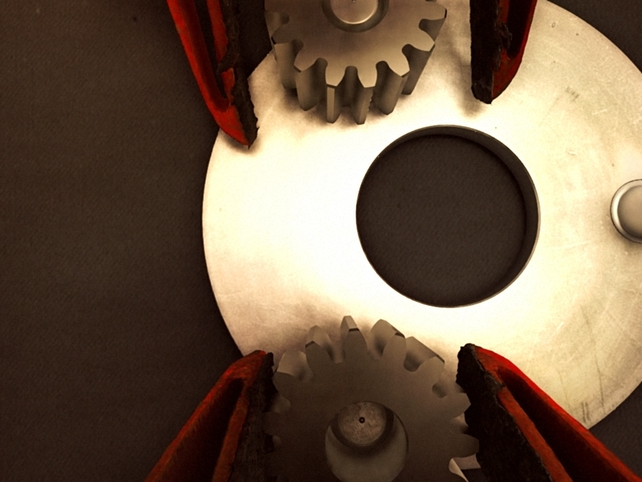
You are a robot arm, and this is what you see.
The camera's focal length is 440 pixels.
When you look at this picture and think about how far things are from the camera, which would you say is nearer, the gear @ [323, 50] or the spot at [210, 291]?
the gear @ [323, 50]
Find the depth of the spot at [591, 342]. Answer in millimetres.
119 millimetres
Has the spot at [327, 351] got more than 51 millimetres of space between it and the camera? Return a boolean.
true
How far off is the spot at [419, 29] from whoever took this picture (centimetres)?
10.0 centimetres
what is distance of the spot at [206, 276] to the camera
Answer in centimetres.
13.0 centimetres
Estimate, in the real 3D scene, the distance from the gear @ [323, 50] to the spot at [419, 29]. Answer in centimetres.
2.2 centimetres
